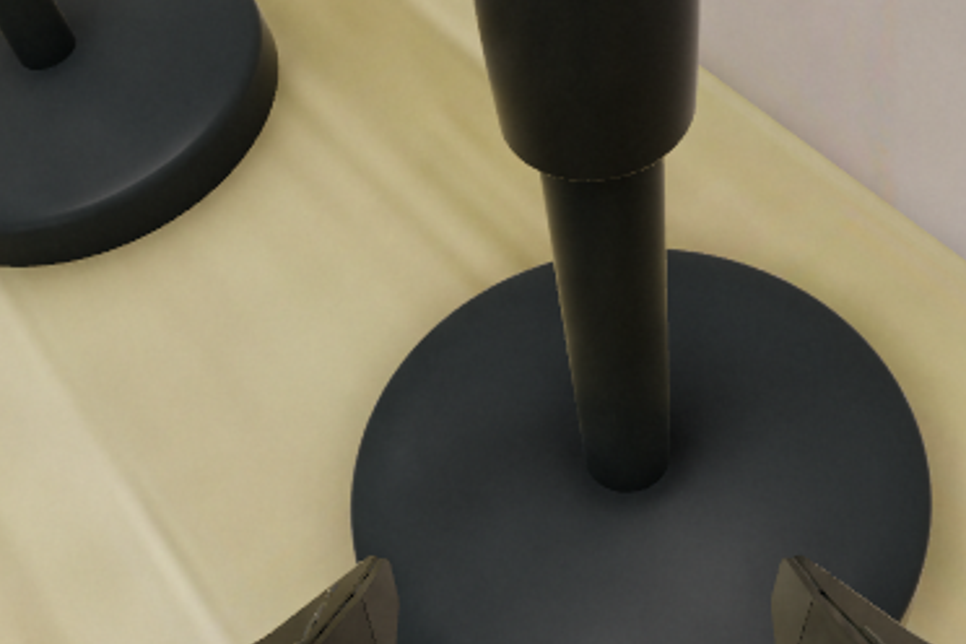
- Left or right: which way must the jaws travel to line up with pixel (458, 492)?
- left
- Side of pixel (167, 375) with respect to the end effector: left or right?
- left
